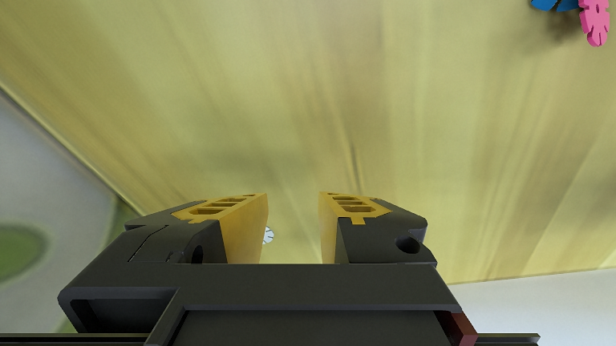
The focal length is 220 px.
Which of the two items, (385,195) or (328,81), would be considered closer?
(328,81)

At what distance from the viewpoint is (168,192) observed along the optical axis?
0.639 ft

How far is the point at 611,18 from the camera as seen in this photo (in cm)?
11.4

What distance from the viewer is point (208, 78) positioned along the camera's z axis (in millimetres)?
135

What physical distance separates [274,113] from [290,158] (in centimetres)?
3.7

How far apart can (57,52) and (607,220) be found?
0.449 metres

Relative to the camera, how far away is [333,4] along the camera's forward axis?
11.3 cm

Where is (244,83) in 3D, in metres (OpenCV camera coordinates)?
(-0.040, -0.055, 0.137)

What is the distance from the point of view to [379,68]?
0.131 meters

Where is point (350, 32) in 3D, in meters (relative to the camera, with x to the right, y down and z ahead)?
(0.023, -0.076, 0.120)

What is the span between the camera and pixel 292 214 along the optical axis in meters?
0.209

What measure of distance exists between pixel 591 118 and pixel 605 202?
0.343ft

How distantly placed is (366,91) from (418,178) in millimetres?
87

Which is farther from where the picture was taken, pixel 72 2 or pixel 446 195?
pixel 446 195

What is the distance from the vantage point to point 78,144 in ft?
0.545

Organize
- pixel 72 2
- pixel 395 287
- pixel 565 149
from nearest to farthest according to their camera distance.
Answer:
pixel 395 287
pixel 72 2
pixel 565 149

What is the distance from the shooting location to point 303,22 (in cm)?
11.8
